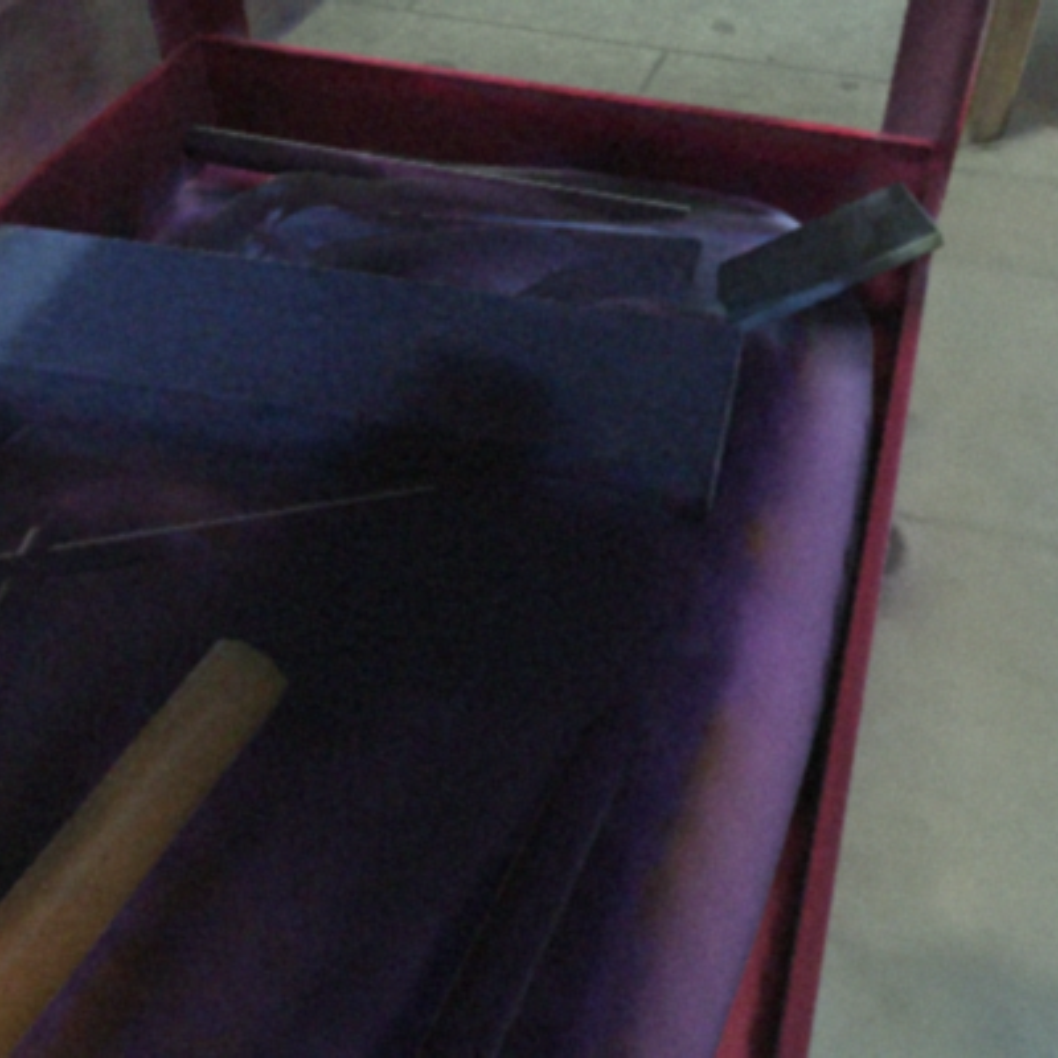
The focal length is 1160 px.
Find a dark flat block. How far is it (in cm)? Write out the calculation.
Position in the image: (792, 255)
Edge pixels: (724, 303), (924, 211)
Span in pixels = √((924 − 724)² + (303 − 211)²) = 220 px
Actual span ≈ 7.8 cm
Distance from the camera = focal length × actual span ÷ span in pixels = 1160 × 7.8 ÷ 220 = 41.1 cm
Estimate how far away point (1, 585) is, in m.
0.342
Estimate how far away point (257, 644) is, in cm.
33.3
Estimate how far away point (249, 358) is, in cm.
38.2
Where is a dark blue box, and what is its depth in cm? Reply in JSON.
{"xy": [625, 435], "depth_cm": 35.8}
